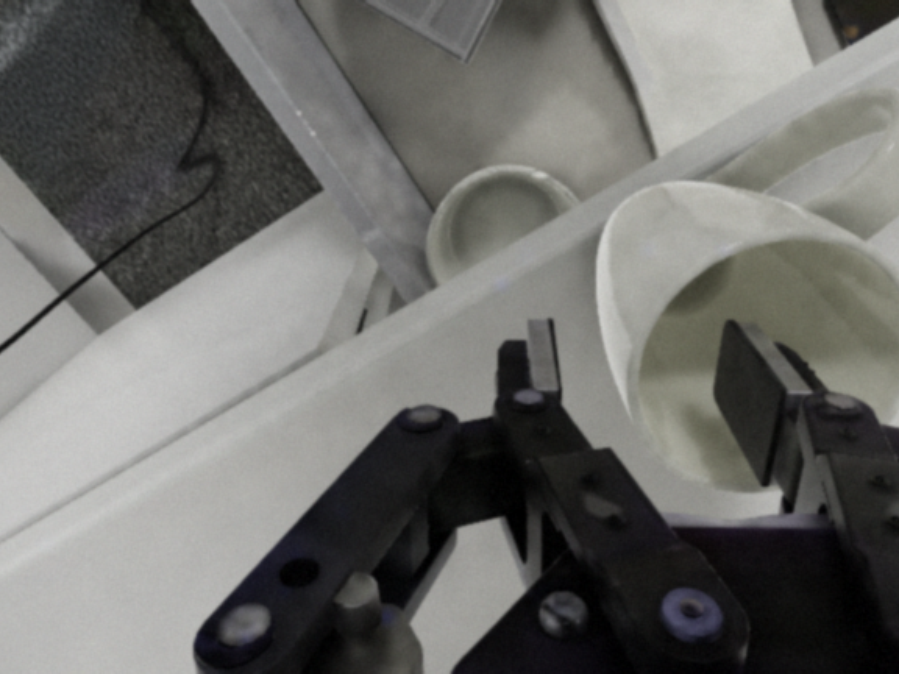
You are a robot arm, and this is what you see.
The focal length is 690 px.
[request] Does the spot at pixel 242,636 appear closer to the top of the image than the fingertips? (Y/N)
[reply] N.
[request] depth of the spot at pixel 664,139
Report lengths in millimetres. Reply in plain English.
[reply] Along the camera's viewing axis, the spot at pixel 664,139 is 423 mm out.
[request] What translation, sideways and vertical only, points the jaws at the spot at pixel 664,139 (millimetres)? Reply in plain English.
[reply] You point straight at the spot at pixel 664,139 after moving 63 mm to the right and 8 mm up.
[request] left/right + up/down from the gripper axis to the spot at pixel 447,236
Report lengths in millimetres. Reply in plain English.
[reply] The in-plane displacement from the gripper axis to the spot at pixel 447,236 amounts to 70 mm to the left and 49 mm down.
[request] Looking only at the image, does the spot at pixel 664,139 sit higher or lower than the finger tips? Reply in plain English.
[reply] The spot at pixel 664,139 is higher in the image.
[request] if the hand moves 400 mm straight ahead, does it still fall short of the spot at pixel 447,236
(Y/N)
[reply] N
